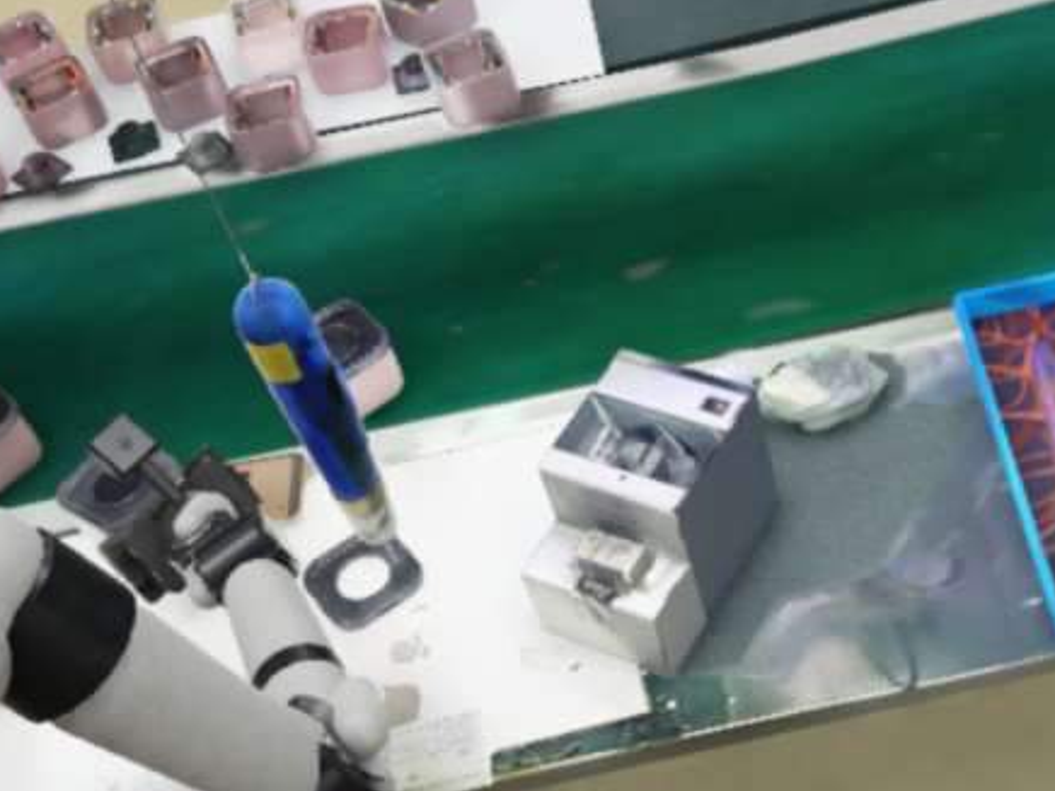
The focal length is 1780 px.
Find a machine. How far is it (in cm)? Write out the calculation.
Pixel: (642, 569)
Opposite edges: (565, 635), (725, 377)
Size in the image = sqrt((725 - 565)^2 + (635 - 377)^2) = 304 px
Actual size ≈ 24.5 cm
Distance = focal length * actual size / size in the image = 1780 * 24.5 / 304 = 143.5 cm
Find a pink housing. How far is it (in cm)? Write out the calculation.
Pixel: (260, 134)
Opposite edges: (227, 134), (311, 111)
Size in the image = sqrt((311 - 227)^2 + (134 - 111)^2) = 87 px
Actual size ≈ 8.9 cm
Distance = focal length * actual size / size in the image = 1780 * 8.9 / 87 = 182.1 cm
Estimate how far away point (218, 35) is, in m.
2.041
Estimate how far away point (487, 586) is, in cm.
149.8
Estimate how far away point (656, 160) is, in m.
1.808
